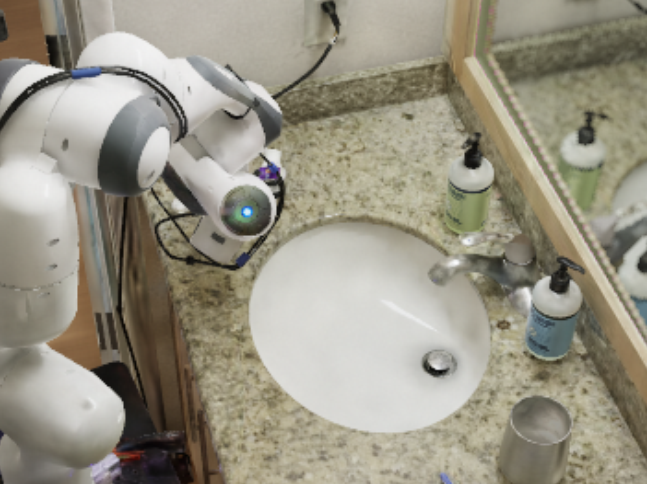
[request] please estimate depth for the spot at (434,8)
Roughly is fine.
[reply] approximately 7 ft
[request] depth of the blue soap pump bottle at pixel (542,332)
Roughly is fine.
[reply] approximately 6 ft
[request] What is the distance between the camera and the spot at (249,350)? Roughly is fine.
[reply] approximately 6 ft
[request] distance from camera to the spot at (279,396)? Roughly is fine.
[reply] approximately 6 ft
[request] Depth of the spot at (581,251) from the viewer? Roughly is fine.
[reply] approximately 6 ft
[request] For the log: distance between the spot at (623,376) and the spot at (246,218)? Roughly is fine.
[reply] approximately 2 ft
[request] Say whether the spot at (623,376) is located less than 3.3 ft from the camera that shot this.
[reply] no
